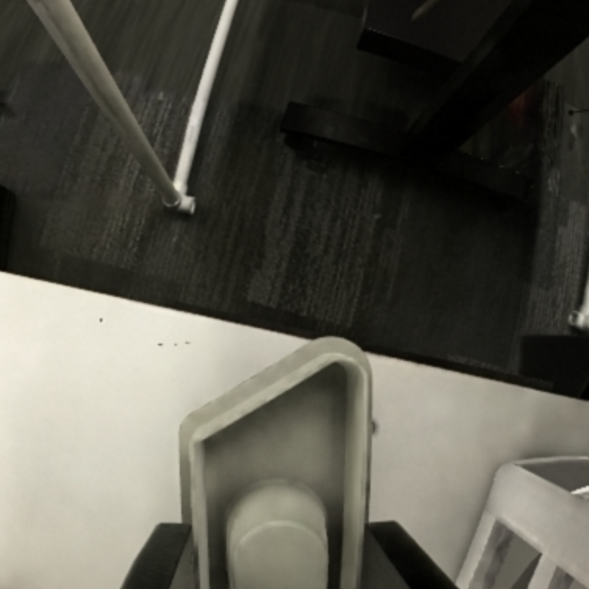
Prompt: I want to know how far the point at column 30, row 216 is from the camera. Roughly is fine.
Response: 100 centimetres

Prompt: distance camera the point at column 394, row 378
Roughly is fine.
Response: 20 centimetres

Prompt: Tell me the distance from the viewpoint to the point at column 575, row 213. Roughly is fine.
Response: 115 centimetres

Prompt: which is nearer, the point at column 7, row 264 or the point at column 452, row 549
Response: the point at column 452, row 549

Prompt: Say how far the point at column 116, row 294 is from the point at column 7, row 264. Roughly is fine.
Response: 31 centimetres

